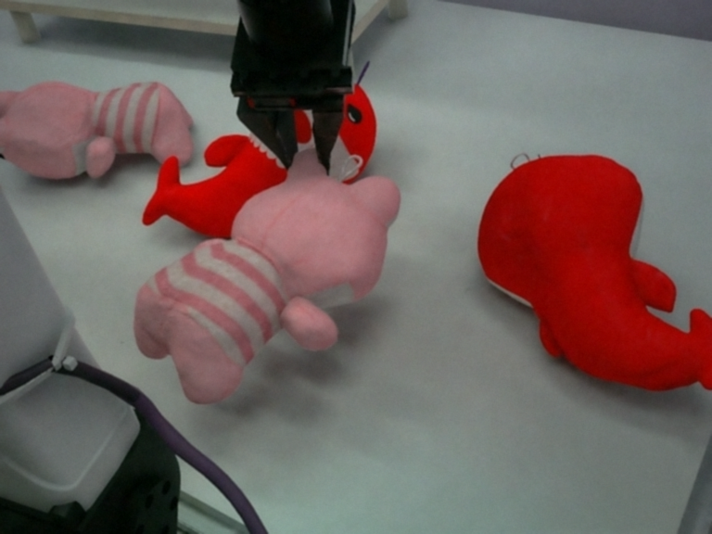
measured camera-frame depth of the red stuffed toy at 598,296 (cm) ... 50.6
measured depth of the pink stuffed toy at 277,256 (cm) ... 50.5
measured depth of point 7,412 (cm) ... 29.4
